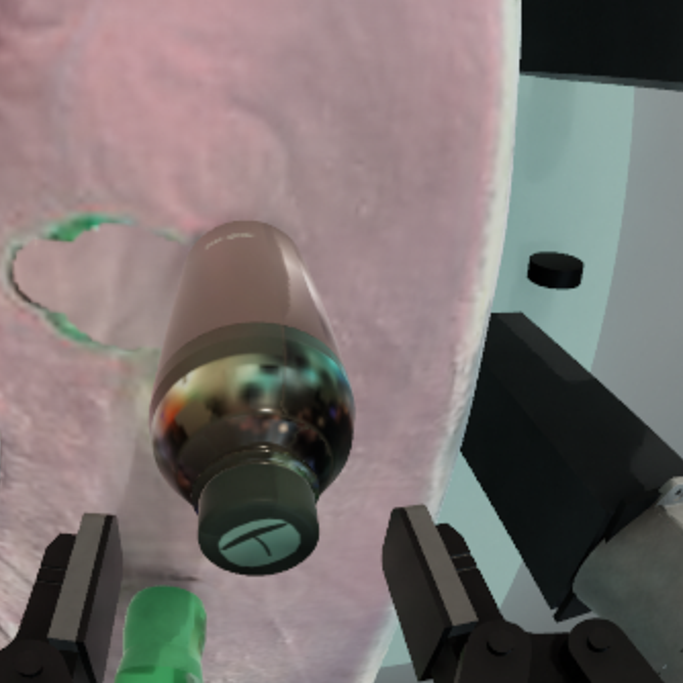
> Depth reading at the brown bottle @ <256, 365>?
Around 15.1 cm.
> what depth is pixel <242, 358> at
15.3 cm.
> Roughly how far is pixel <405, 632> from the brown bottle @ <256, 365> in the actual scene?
Close to 7.9 cm.
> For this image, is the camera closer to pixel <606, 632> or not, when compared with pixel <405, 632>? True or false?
True.
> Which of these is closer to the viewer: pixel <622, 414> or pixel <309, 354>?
That would be pixel <309, 354>.
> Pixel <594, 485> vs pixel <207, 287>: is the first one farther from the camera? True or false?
True.
